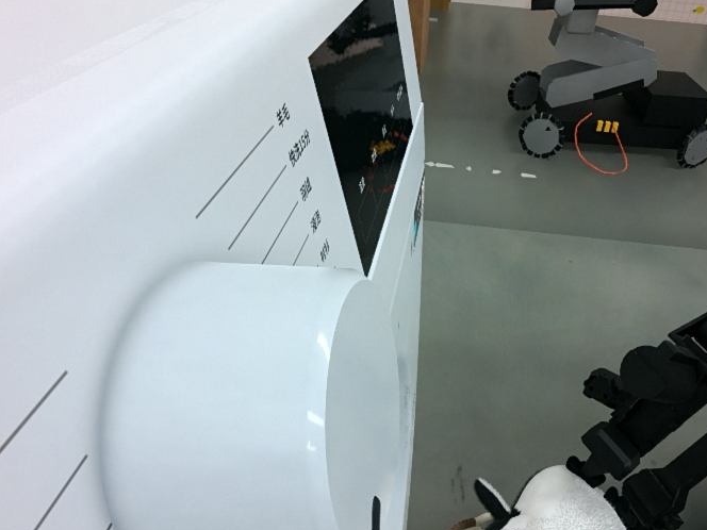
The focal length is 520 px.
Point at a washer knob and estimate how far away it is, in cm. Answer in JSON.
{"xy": [245, 337], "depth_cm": 7.1}
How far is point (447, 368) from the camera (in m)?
1.20
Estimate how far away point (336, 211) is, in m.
0.17
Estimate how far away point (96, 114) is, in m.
0.08
